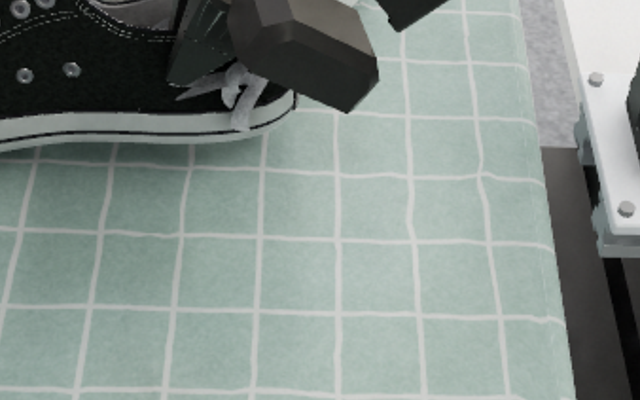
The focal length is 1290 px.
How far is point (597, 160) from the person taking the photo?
0.711m

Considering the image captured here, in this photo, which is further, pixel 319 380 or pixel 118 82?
pixel 118 82

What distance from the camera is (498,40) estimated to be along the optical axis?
766 mm

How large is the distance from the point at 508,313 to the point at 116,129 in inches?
8.53

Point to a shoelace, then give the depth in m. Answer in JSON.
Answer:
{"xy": [237, 124], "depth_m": 0.636}

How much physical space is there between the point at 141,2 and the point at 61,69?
0.193 feet

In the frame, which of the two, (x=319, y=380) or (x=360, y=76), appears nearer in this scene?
(x=360, y=76)

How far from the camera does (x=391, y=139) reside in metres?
0.704

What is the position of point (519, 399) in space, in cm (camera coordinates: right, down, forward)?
(9.2, 9.2, 58.9)

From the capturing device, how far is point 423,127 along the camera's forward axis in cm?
71.2

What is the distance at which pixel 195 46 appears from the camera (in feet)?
1.982

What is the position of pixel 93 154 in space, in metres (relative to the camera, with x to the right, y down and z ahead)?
(-0.118, -0.024, 0.683)

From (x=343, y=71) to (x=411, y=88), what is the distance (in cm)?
20.7

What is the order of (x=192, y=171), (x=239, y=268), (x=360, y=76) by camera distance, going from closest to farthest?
(x=360, y=76) < (x=239, y=268) < (x=192, y=171)

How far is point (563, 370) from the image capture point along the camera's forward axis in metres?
0.603

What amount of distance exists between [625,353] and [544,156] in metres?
0.296

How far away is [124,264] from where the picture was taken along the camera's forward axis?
2.077ft

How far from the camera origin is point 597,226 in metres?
0.715
